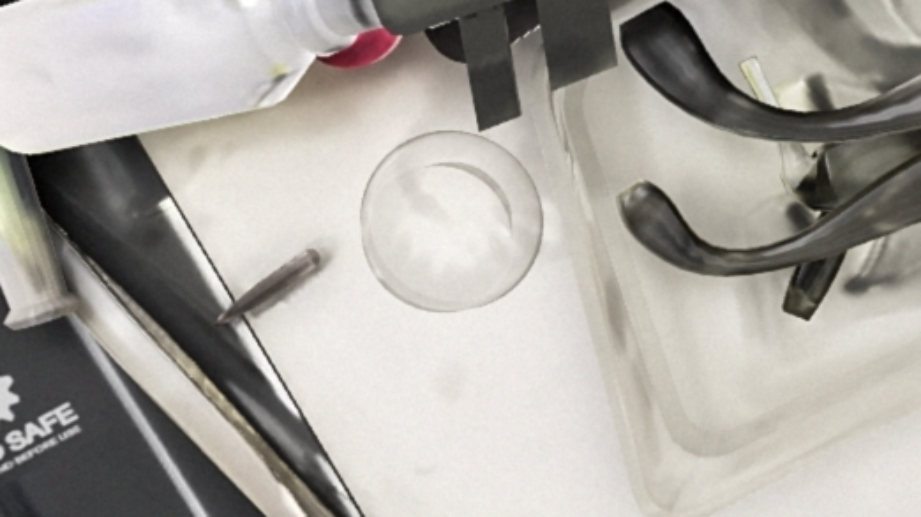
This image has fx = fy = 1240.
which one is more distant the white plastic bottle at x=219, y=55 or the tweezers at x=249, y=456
tweezers
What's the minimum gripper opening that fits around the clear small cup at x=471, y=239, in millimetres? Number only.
36
